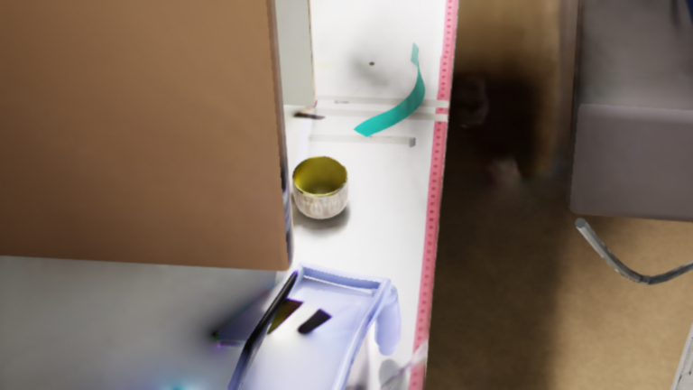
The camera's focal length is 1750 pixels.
distance camera the cup
Answer in a sentence. -> The camera sees the cup at a depth of 1.69 meters.
Tell me if the cup would slide into a 0.1 meters opening without touching the sides. -> Yep
